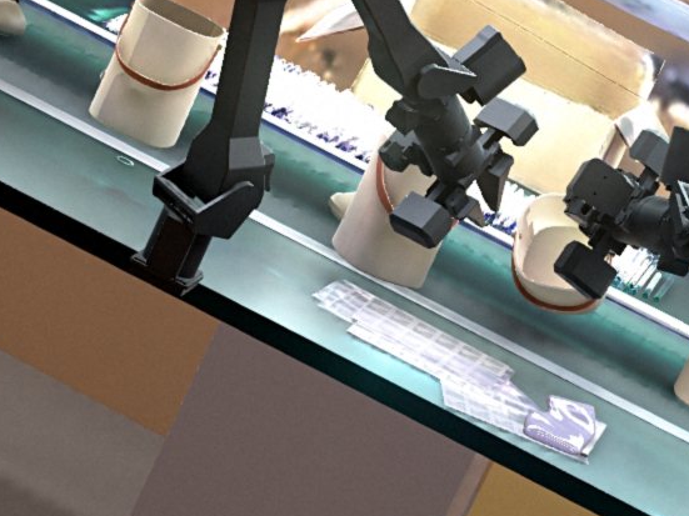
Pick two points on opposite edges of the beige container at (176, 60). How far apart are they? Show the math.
Physical size: about 10.8 cm
Opposite edges: (115, 51), (198, 92)
Size in pixels = sqrt((198 - 115)^2 + (92 - 51)^2) = 93 px
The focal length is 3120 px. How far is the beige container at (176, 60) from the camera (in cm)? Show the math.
Depth = focal length * physical size / size in pixels = 3120 * 10.8 / 93 = 362.3 cm
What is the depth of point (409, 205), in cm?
327.7
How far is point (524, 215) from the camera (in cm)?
339.8
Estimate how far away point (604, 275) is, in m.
3.32
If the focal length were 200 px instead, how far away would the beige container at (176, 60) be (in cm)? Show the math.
Depth = focal length * physical size / size in pixels = 200 * 10.8 / 93 = 23.2 cm
